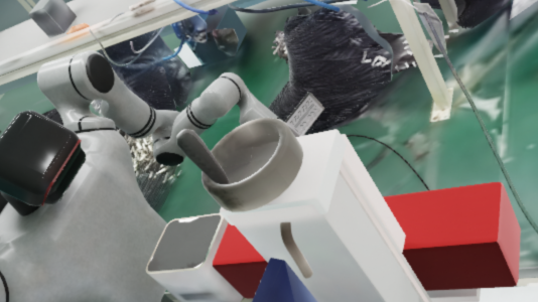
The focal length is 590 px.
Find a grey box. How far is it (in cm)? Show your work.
Location: (49, 15)
Edge pixels: (39, 0), (66, 30)
Size in the image = √((66 - 39)² + (30 - 0)²) = 40 px
Actual size ≈ 10.5 cm
Depth = focal length · actual size / size in the image = 590 · 10.5 / 40 = 154.9 cm
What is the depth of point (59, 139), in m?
0.83
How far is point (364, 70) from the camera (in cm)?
142.2
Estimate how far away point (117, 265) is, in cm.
95.2
